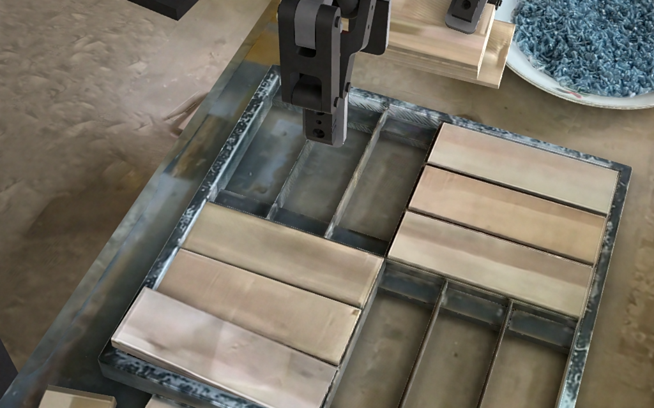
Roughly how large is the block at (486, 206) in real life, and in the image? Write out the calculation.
Physical size ≈ 14.4 cm
Edge pixels: (417, 184), (599, 242)
Size in the image = √((599 - 417)² + (242 - 184)²) = 191 px
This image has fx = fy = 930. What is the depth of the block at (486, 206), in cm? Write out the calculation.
Distance = focal length × physical size / size in the image = 930 × 14.4 / 191 = 70.1 cm
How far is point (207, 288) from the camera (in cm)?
66.9
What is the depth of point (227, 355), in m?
0.629
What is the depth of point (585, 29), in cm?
84.0
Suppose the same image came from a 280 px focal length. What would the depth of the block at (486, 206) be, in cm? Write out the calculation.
Distance = focal length × physical size / size in the image = 280 × 14.4 / 191 = 21.1 cm
